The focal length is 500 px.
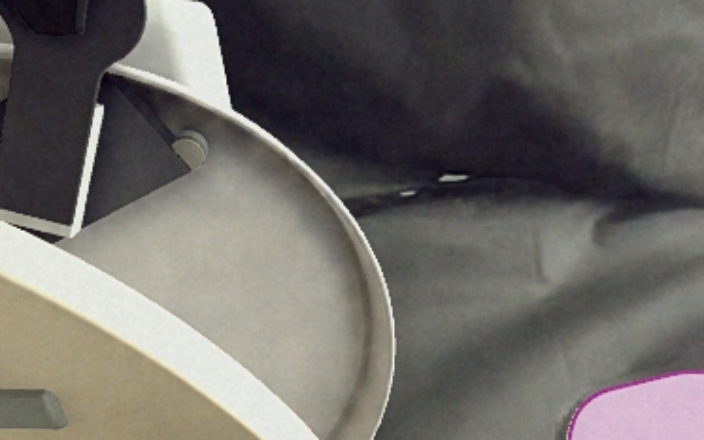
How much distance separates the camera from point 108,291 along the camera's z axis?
4.17 inches

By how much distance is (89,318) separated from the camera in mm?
98

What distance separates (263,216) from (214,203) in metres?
0.024

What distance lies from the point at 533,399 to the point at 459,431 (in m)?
0.114

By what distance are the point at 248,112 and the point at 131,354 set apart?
1.871ft

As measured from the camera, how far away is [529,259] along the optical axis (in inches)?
28.78

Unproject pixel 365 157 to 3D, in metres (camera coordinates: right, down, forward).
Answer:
(0.025, -0.087, 0.734)

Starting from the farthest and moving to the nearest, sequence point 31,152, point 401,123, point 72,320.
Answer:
point 401,123, point 31,152, point 72,320

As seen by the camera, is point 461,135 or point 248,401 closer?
point 248,401

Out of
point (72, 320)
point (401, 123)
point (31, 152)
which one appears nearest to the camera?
point (72, 320)

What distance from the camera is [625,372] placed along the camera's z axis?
0.608 metres

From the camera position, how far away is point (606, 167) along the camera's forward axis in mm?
723

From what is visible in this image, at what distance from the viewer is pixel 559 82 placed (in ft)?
1.958

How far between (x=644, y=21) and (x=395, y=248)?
1.411 feet

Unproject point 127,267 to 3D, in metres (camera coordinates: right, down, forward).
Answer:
(-0.109, 0.025, 0.269)

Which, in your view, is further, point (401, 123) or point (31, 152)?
point (401, 123)

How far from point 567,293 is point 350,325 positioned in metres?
0.511

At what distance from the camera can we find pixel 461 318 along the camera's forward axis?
662mm

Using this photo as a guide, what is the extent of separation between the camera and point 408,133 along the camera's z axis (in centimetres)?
65.9

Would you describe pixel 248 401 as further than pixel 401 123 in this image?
No

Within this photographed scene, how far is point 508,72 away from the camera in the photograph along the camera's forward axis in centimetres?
59.6

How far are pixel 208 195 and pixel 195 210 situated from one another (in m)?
0.010

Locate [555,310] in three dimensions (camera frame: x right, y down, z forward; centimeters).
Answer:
(30.3, 13.3, 68.3)
